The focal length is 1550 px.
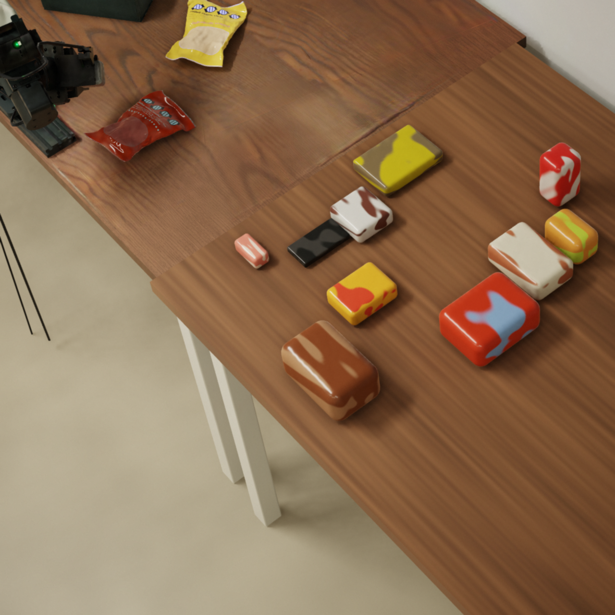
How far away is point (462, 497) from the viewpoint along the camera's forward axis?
218.8cm

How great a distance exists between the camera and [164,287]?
2.486 meters

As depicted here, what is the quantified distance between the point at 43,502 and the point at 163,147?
864mm

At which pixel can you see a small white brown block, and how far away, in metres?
(356,209), 2.499 metres

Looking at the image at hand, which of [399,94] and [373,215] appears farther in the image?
[399,94]

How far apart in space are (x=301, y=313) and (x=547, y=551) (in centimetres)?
55.5

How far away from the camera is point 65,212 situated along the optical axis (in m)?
3.630

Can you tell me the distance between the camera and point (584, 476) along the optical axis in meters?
2.186

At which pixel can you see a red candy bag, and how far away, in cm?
(134,129), 266.7 cm

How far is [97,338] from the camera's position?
11.122ft

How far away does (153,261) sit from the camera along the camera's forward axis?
8.295 ft

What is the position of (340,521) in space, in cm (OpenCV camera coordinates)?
(6.5, 41.8, 304.2)

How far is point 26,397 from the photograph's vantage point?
331.4cm

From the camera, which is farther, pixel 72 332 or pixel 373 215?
pixel 72 332

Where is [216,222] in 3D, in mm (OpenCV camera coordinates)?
(-149, -141, 2564)

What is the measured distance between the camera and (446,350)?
7.696ft

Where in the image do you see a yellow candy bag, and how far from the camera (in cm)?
[207, 35], 280.8 cm

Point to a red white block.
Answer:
(553,169)

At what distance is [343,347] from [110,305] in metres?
1.257

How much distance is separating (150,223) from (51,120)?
0.233 m

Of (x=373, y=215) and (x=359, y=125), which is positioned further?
(x=359, y=125)

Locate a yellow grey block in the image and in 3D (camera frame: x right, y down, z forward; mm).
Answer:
[397, 161], at (148, -241, 2562)
